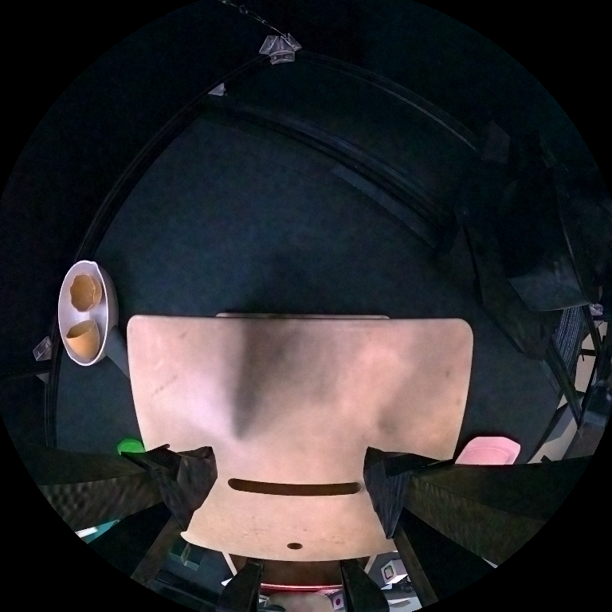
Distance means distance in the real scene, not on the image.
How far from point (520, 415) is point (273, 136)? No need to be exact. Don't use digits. Forty-seven centimetres
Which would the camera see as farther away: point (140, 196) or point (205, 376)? Point (140, 196)
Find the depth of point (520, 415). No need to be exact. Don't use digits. Eighteen centimetres
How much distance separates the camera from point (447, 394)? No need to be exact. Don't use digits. Seven centimetres
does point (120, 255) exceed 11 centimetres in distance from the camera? Yep
